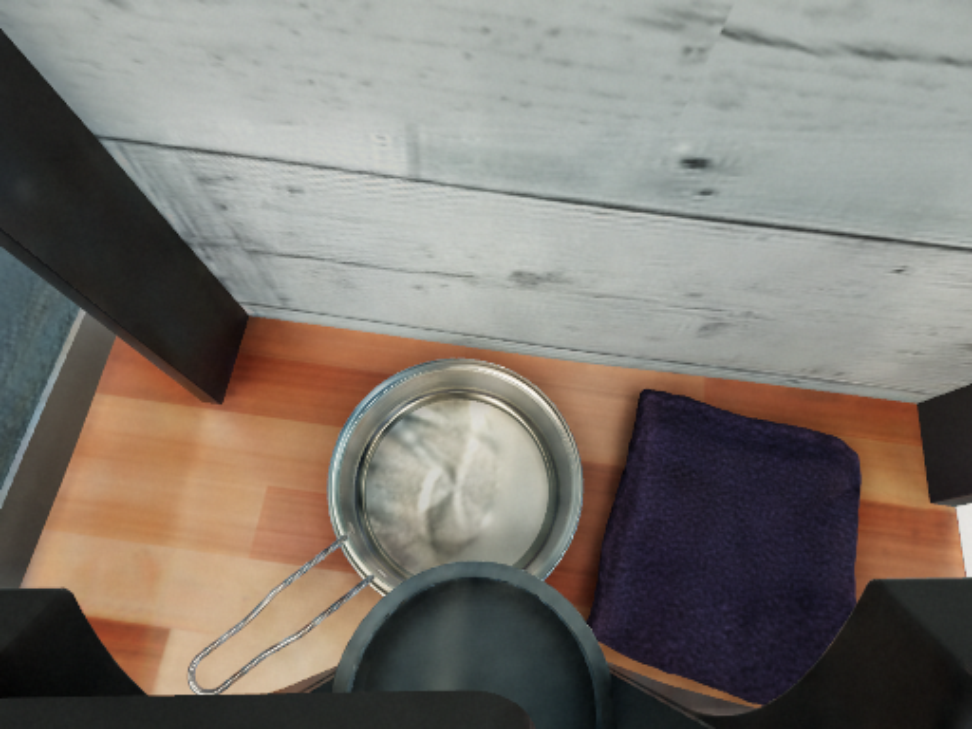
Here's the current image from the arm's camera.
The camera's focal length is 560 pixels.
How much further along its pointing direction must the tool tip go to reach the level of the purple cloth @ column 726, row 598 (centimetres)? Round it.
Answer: 6 cm
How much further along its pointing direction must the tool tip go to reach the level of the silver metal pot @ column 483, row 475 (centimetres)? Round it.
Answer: 10 cm
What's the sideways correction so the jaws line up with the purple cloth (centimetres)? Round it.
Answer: Right 10 cm
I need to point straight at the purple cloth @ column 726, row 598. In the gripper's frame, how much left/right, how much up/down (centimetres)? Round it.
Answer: Right 10 cm; down 4 cm
